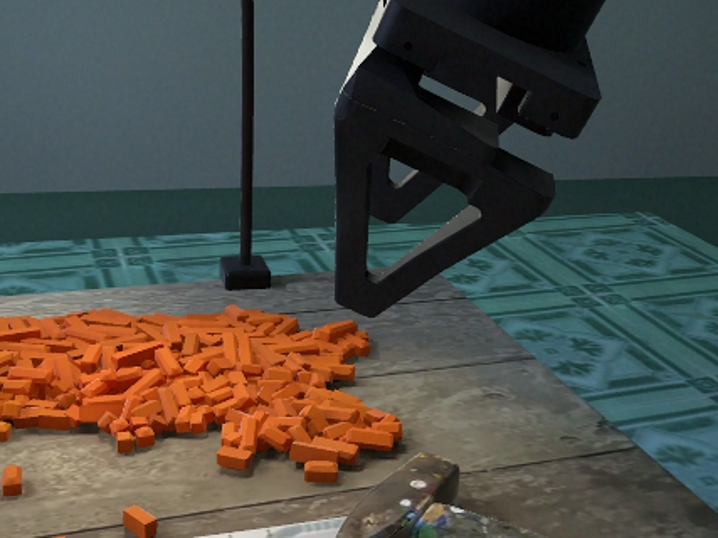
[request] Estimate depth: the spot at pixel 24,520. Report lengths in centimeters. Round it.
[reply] 41 cm
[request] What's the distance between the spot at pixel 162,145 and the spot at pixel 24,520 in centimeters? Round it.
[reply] 166 cm
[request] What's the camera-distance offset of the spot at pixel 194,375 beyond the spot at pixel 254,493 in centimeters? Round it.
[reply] 8 cm
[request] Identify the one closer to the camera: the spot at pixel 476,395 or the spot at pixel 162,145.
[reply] The spot at pixel 476,395
